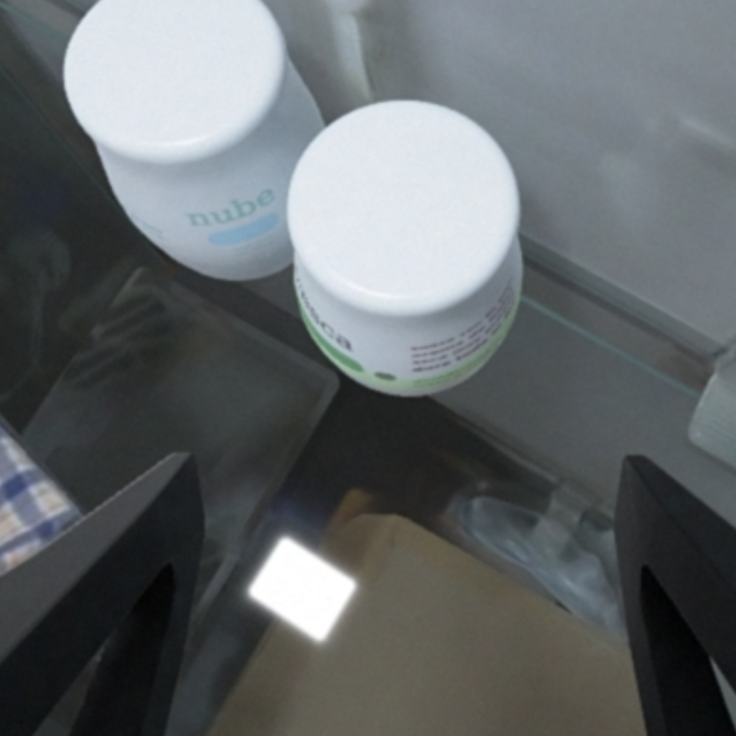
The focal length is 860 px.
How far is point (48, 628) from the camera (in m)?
0.075
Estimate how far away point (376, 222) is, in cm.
16.5
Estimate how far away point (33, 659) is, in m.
0.072
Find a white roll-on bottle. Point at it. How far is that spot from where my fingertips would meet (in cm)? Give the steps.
Where the fingertips would meet: pixel (410, 489), depth ~ 12.1 cm
White roll-on bottle: pixel (401, 274), depth ~ 16.1 cm
Forward = object depth - fingertip depth = 16.1 - 12.1 = 4.0 cm
Right of the fingertips ~ -0.3 cm
Down from the fingertips ~ -3.0 cm
Total distance = sqrt(forward**2 + right**2 + down**2) = sqrt(4.0**2 + (-0.3)**2 + (-3.0)**2) = 5.0 cm
